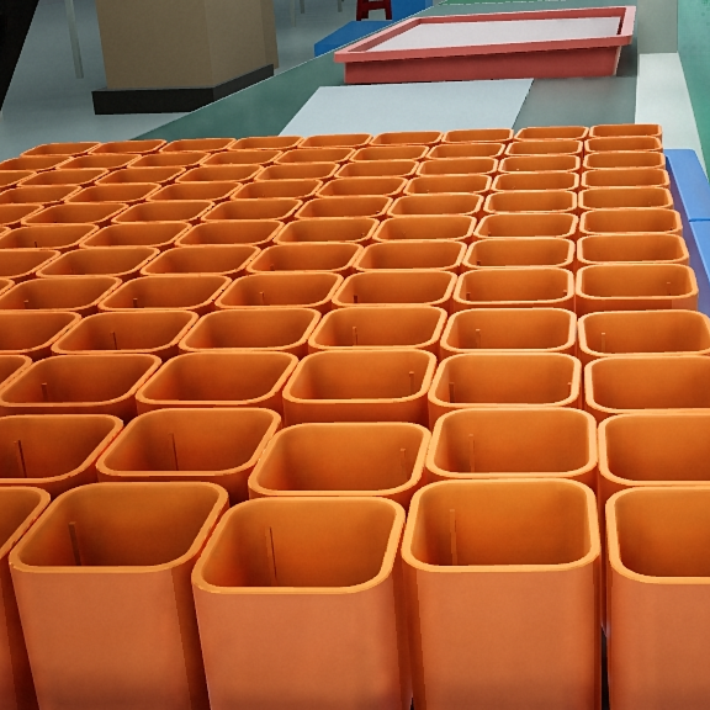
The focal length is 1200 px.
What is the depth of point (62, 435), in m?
0.253
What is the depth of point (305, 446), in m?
0.243
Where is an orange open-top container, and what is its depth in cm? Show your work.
Location: (625, 244)
Endpoints: (577, 253), (686, 248)
Size in the image = √((686 - 577)² + (253 - 248)²) = 109 px
Real size ≈ 3.2 cm
Distance from the camera = focal length × real size / size in the image = 1200 × 3.2 / 109 = 35.2 cm
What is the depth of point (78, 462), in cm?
25.5
